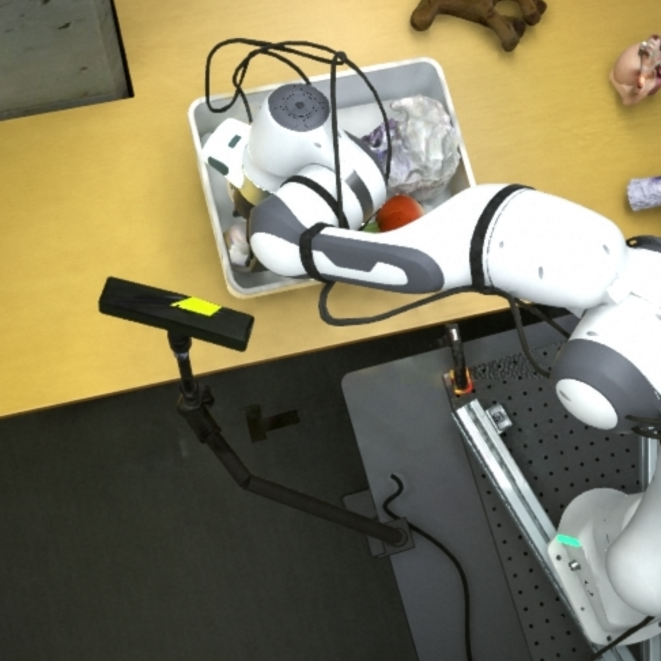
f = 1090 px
Assess if the spot at pixel 80,620 is at a larger distance from the camera than the spot at pixel 140,143. Return a boolean.
True
Between the spot at pixel 8,19 and the spot at pixel 260,131, which is further from where the shot was taken?
The spot at pixel 8,19
Looking at this photo, what's the depth of the spot at pixel 618,415?
1.02 metres
